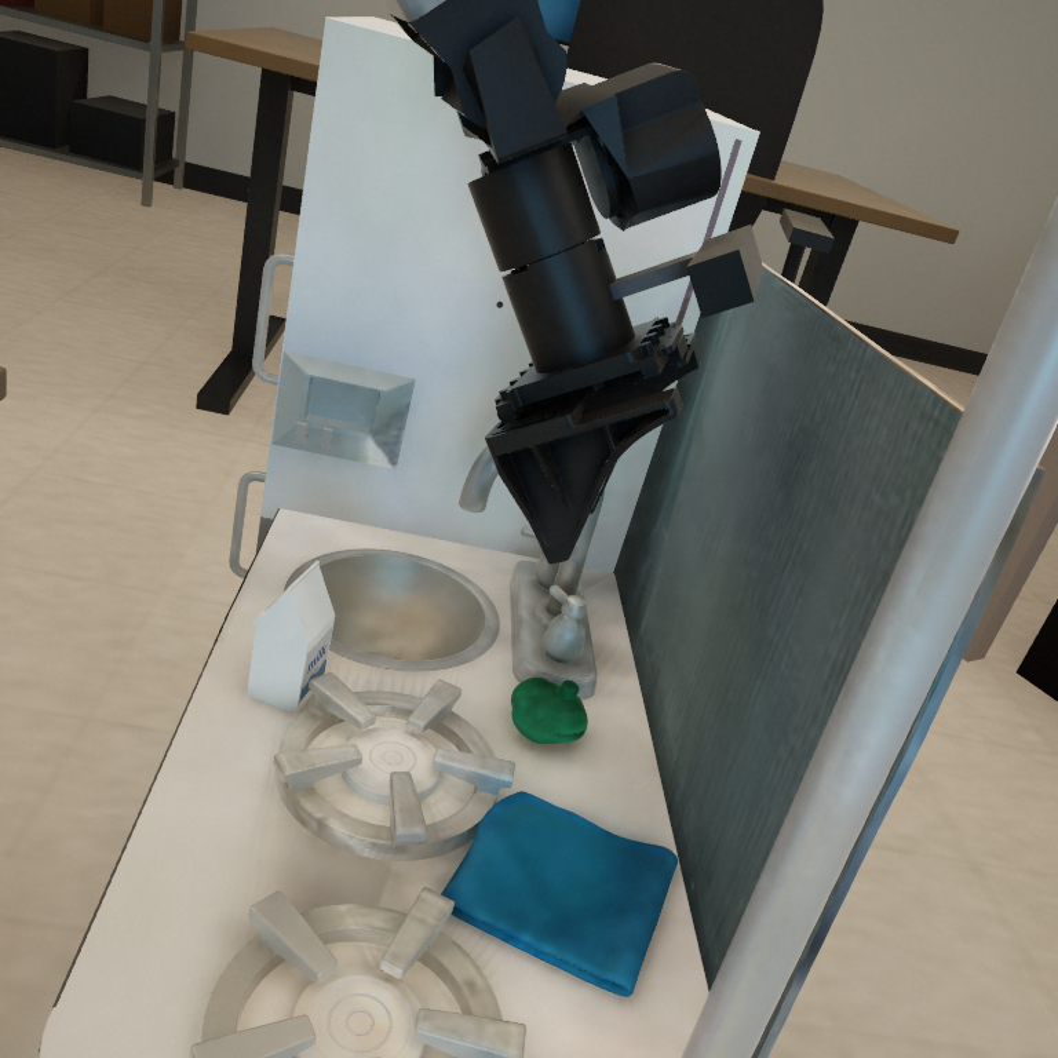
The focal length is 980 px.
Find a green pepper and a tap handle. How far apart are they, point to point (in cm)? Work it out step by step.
Green pepper: pixel (564, 718), depth ≈ 62.2 cm
Tap handle: pixel (568, 633), depth ≈ 68.5 cm
Gap across the image ≈ 4.8 cm
Depth gap = 68.5 - 62.2 = 6.3 cm
Distance = sqrt(gap across the image^2 + depth gap^2) = sqrt(4.8^2 + 6.3^2) = 7.9 cm
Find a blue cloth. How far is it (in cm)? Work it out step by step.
Pixel: (579, 927)
Opposite edges: (467, 852), (655, 926)
Apparent span = sqrt((655 - 467)^2 + (926 - 852)^2) = 202 px
Physical span ≈ 10.6 cm
Depth = focal length * physical span / apparent span = 980 * 10.6 / 202 = 51.4 cm
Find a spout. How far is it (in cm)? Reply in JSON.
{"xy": [474, 492], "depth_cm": 68.4}
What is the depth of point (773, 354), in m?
0.625
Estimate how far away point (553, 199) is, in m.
0.484
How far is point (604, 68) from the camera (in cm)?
195.5
